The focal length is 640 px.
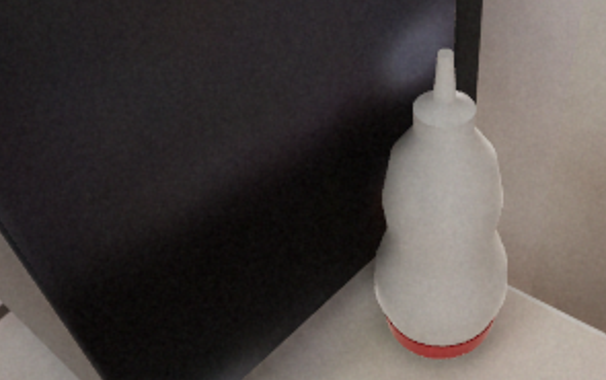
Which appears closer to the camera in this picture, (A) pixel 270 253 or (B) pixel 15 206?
(B) pixel 15 206

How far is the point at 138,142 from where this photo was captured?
0.606 feet

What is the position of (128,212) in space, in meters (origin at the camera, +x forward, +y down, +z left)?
(0.193, 0.006, 0.047)

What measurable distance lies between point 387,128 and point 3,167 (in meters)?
0.147

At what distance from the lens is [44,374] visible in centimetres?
32.1

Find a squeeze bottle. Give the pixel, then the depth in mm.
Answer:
[440, 216], 226 mm

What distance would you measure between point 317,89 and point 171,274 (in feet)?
0.253

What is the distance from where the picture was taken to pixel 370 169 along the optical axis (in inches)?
10.71

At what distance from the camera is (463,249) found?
23.6 cm

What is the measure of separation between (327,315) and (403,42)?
0.463ft

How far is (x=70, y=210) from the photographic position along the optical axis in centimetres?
18.0

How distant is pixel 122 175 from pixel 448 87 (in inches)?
4.04

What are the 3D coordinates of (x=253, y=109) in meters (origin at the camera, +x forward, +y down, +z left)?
(0.209, -0.025, 0.014)

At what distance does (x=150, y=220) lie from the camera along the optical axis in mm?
200

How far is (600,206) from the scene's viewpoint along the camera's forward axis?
1.327 feet

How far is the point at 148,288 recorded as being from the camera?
21.2cm
